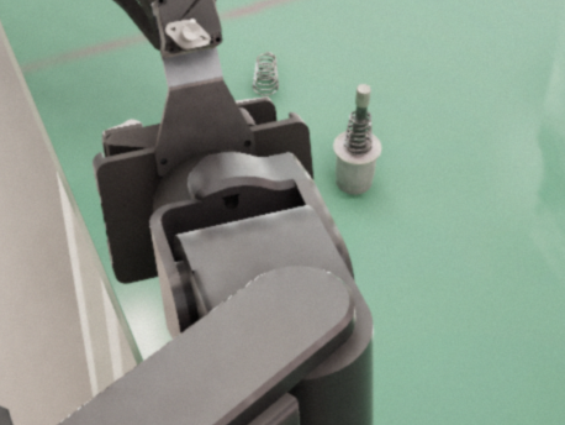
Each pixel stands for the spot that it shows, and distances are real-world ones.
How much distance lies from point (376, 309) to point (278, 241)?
261 mm

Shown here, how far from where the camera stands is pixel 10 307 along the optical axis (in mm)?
1645

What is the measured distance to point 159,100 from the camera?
33.42 inches

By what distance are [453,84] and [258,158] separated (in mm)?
352

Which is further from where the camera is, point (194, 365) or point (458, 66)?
point (458, 66)

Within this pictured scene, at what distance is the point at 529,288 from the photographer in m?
0.751

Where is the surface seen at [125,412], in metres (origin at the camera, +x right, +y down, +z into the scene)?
(-0.052, 0.066, 0.402)

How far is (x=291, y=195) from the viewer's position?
53.0 centimetres

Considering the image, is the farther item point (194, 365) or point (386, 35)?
point (386, 35)

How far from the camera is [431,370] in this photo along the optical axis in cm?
71.0

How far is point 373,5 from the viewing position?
0.922 meters

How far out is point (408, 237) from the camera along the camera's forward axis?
2.541 ft

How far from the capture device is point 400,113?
84.8 centimetres

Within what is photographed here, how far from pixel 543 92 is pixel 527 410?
26.5 cm

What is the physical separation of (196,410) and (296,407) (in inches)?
1.41

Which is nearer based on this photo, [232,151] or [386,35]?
[232,151]

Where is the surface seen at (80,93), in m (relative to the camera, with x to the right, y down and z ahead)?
(-0.141, -0.083, 0.851)
